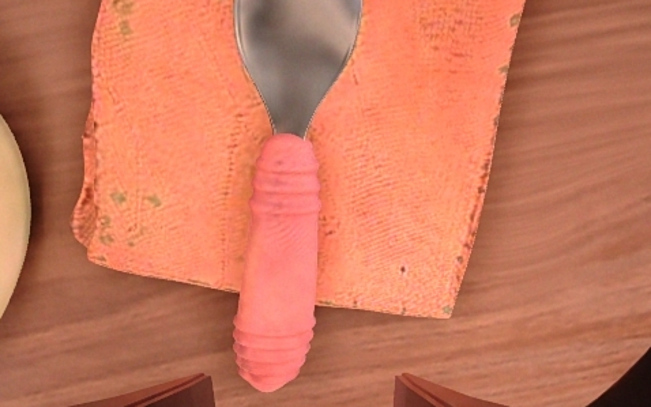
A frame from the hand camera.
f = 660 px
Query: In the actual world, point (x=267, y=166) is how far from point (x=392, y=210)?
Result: 3.7 centimetres
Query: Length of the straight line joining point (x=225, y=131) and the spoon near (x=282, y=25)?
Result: 3.1 centimetres
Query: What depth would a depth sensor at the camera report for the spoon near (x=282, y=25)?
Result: 16.1 centimetres
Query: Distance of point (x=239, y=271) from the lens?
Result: 18.4 centimetres
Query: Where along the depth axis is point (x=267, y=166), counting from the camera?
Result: 16.6 centimetres
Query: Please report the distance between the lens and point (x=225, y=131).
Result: 17.1 centimetres
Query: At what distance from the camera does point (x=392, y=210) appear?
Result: 17.9 centimetres
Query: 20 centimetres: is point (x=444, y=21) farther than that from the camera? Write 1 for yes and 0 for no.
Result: 0
